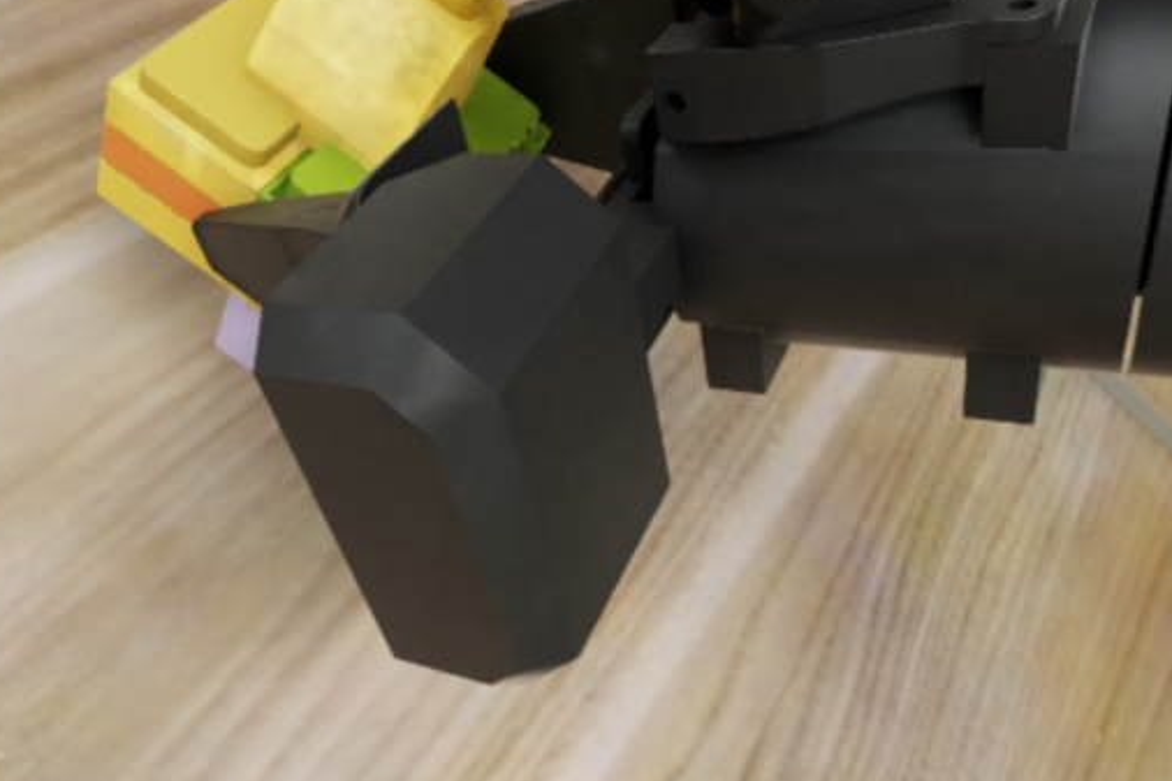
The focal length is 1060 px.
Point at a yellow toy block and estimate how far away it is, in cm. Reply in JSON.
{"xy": [244, 133], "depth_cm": 18.8}
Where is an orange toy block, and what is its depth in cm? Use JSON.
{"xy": [181, 191], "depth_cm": 19.9}
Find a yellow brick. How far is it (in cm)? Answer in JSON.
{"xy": [376, 47], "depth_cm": 18.6}
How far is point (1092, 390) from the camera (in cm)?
43.0
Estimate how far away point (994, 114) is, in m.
0.130
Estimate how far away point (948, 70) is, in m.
0.129
